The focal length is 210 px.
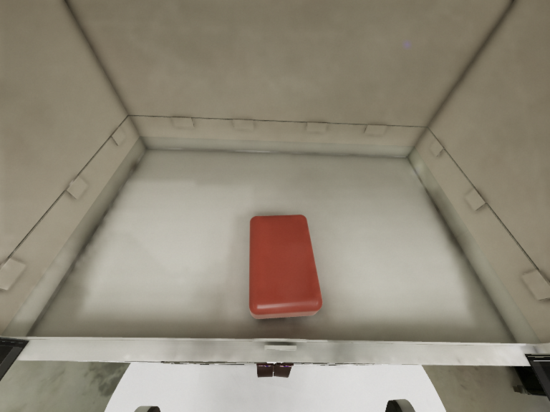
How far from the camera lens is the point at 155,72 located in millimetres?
257

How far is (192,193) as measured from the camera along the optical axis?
29.0 cm

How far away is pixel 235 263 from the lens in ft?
0.76

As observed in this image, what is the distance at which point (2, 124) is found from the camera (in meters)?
0.16

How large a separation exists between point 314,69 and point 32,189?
313 mm

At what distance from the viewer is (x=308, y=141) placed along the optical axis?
0.34 metres

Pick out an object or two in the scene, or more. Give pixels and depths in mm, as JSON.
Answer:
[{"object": "red rounded rectangular block", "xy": [278, 283], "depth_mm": 183}]

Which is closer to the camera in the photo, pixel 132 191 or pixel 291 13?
pixel 291 13

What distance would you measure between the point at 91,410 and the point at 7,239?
152.1cm

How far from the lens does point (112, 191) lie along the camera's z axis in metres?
0.28

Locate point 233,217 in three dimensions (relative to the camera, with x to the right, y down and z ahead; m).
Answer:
(-0.054, 0.014, 0.269)

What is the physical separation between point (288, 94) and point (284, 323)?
0.898ft

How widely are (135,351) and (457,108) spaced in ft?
1.38

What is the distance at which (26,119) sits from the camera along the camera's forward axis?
177mm

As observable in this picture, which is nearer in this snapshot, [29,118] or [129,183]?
[29,118]

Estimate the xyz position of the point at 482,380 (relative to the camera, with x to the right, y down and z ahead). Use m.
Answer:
(1.193, 1.007, 1.188)

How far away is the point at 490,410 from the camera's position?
3.646 feet

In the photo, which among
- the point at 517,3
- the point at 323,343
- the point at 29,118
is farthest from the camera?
the point at 517,3
